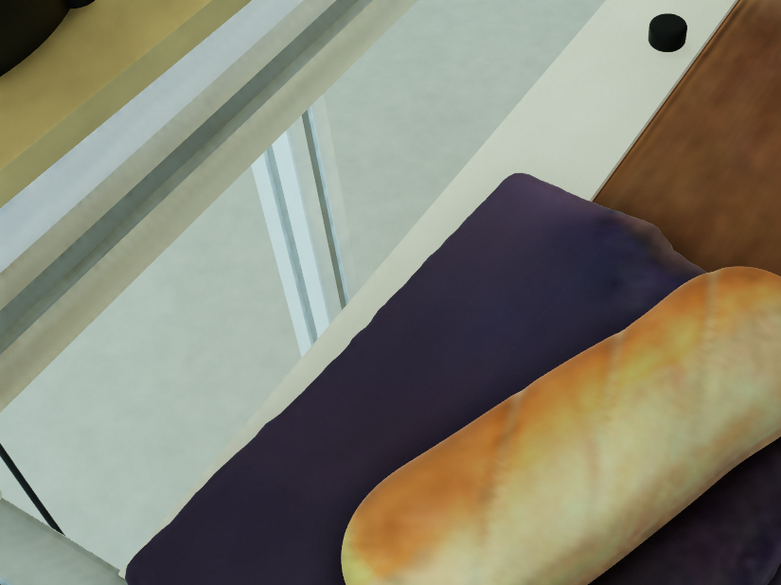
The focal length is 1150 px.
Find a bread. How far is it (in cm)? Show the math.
Location: (579, 434)
Endpoints: (535, 379), (641, 543)
Apparent size = sqrt((641 - 535)**2 + (543 - 379)**2) = 195 px
True size ~ 3.2 cm
Distance from the camera = focal length * true size / apparent size = 1150 * 3.2 / 195 = 18.9 cm
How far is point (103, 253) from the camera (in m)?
0.244
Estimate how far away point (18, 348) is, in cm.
23.2
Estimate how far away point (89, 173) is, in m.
0.220
